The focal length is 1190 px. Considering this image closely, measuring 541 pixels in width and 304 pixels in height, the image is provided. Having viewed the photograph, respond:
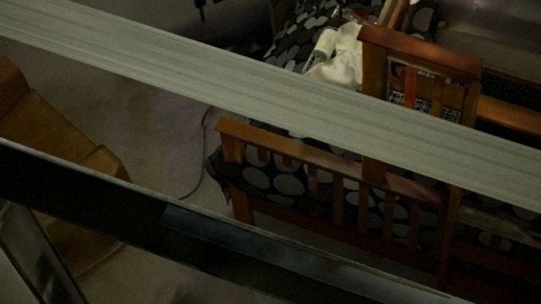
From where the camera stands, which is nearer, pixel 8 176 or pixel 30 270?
pixel 8 176

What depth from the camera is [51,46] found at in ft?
8.11

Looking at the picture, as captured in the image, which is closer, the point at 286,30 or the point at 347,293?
the point at 347,293

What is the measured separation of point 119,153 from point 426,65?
228.4 centimetres

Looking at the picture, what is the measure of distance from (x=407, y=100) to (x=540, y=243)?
72.7cm

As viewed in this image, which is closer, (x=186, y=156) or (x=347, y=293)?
(x=347, y=293)

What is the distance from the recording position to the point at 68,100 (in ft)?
18.12

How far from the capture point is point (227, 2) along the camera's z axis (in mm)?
5714

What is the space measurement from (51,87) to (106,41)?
3.23m

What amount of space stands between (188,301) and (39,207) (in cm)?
208.7

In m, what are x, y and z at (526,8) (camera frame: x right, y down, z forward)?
(0.768, -0.433, 3.590)

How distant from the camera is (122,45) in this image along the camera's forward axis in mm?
2402

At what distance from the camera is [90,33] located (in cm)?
241.7

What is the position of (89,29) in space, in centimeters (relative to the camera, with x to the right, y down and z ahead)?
(-36.6, -24.8, 241.3)

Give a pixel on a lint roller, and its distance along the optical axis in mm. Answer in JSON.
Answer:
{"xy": [325, 41], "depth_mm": 4158}

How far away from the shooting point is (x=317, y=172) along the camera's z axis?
4.36 m

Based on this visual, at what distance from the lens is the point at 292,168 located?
14.548 feet

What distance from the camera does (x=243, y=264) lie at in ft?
9.48
